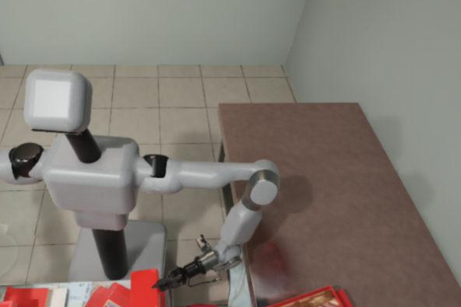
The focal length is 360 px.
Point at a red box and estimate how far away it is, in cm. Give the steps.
Position in the image: (142, 280)
Edges: (130, 293), (159, 293)
Size in pixels = 159 − 130 = 29 px
True size ≈ 10.5 cm
Distance from the camera = focal length × true size / size in pixels = 360 × 10.5 / 29 = 130.3 cm
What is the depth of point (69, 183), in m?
1.096
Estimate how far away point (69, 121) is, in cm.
85.4
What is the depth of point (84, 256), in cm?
186.9
